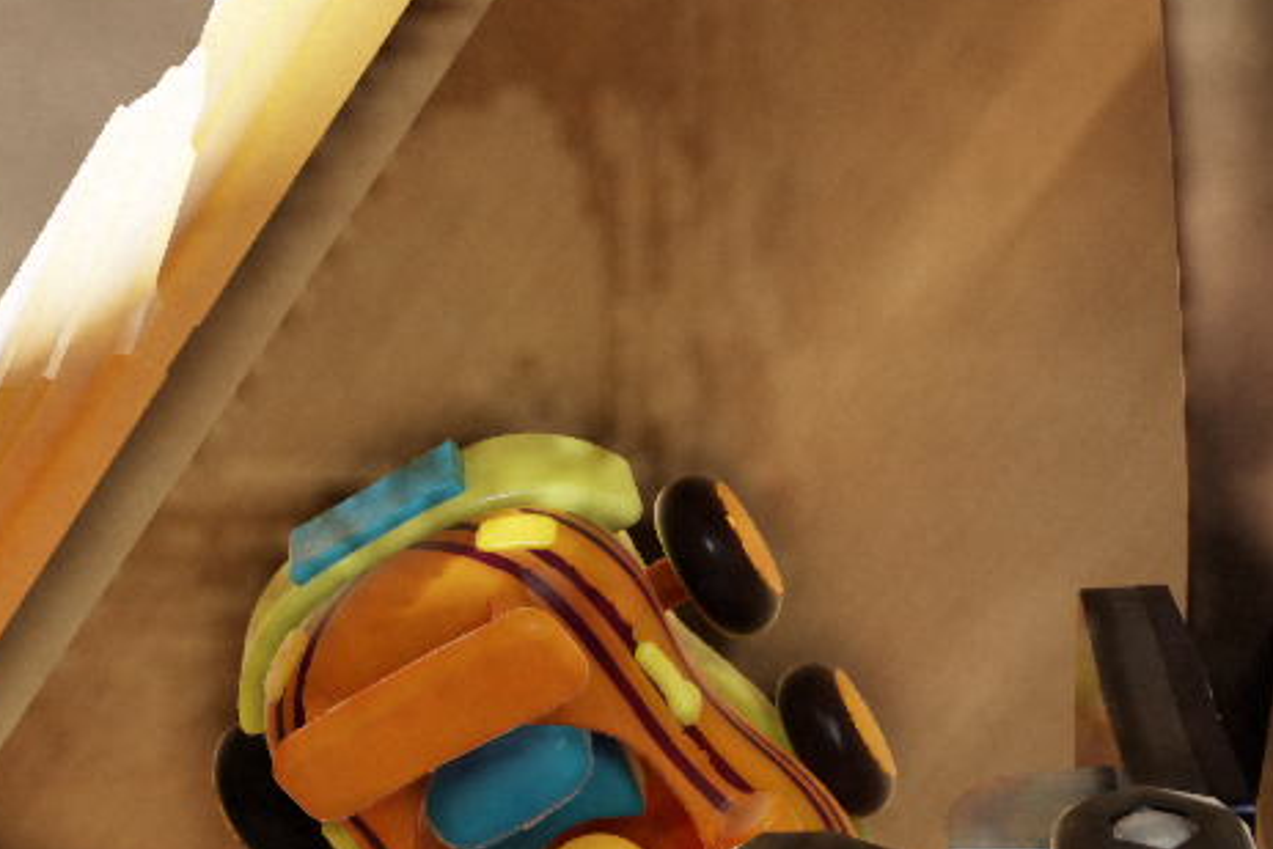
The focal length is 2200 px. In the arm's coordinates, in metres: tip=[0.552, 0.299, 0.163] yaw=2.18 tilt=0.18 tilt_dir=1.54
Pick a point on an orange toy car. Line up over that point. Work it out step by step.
Orange toy car: pixel (515, 704)
Where the gripper would land: (822, 53)
Gap right in the image ≈ -0.056 m
Gap up in the image ≈ -0.079 m
Image right, in the arm's axes = (cos(yaw), sin(yaw)) = (cos(2.18), sin(2.18)) = (-0.572, 0.820)
Image up, in the arm's axes = (-sin(yaw), cos(yaw)) = (-0.820, -0.572)
Move = gap right · image right + gap up · image up = -0.056 · (-0.572, 0.820) + (-0.079) · (-0.820, -0.572) = (0.097, -0.001) m
New position = tip + move = (0.552, 0.299) + (0.097, -0.001) = (0.649, 0.298) m
Distance to move = √(0.097² + (-0.001)²) = 0.097 m
Lined up before moving (within 0.02 m)? 0.097 ≥ 0.02, so no
